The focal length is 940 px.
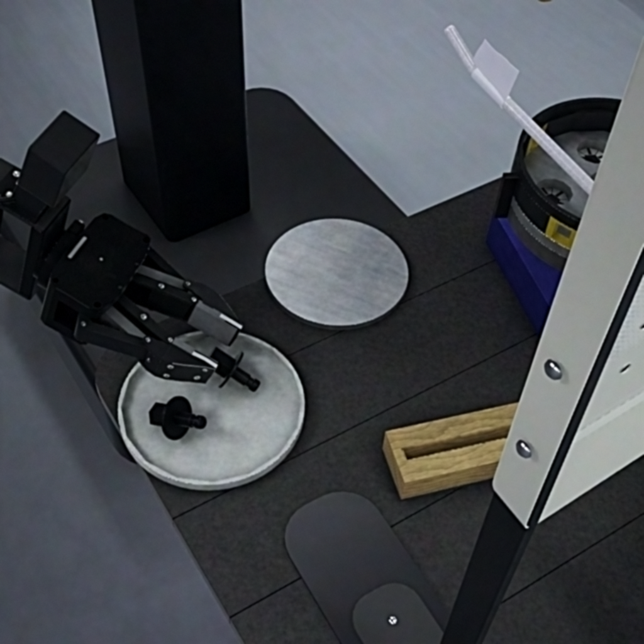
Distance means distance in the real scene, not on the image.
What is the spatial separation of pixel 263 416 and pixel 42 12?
5.906ft

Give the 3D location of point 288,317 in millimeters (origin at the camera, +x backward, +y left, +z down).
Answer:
(-789, 28, -4)

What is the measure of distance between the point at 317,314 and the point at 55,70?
1.523 meters

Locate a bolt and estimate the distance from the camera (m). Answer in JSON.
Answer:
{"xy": [224, 360], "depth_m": 0.721}

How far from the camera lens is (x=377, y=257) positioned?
2.715 feet

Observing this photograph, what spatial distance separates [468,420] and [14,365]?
1.079m

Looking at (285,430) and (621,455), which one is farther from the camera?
(285,430)

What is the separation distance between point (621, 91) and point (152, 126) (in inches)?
48.91

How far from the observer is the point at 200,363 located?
68.7 centimetres

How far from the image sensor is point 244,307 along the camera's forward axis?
0.794 metres

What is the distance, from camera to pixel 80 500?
142.7 centimetres

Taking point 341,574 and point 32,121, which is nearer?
point 341,574

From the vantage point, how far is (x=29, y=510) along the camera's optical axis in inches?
55.63

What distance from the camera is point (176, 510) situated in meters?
0.673

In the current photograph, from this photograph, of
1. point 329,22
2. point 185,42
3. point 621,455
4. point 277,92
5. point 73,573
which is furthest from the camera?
point 329,22

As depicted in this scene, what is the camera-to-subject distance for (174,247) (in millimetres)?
1473

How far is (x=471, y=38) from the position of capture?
2.221 metres

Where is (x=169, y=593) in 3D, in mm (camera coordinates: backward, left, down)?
(-1342, 217, 386)

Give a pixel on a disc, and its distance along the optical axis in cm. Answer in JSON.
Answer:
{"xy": [314, 289], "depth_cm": 80.1}
